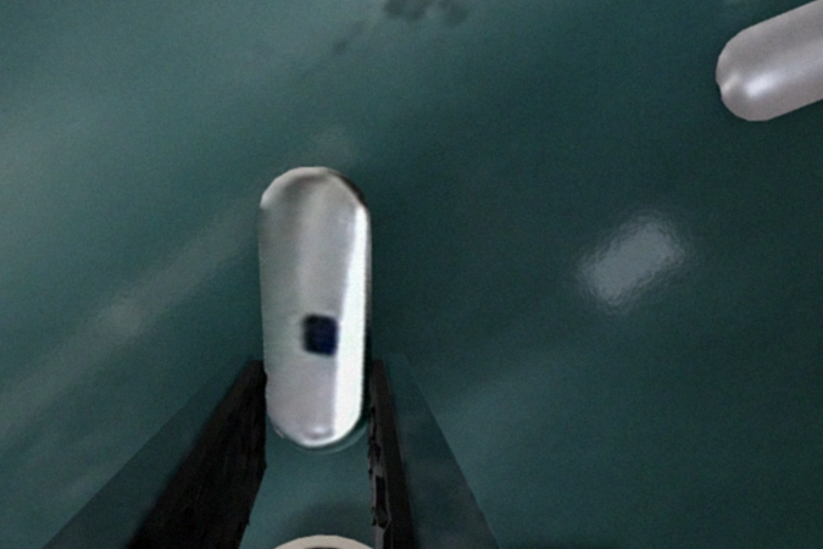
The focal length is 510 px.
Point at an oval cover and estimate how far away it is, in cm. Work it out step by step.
Position in the image: (313, 316)
Edges: (312, 167), (318, 453)
Apparent span = sqrt((318 - 312)**2 + (453 - 167)**2) = 286 px
Actual span ~ 5.3 cm
Distance = focal length * actual span / apparent span = 510 * 5.3 / 286 = 9.5 cm
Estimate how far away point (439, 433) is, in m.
0.063
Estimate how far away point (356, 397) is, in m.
0.094
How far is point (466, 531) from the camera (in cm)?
4.5
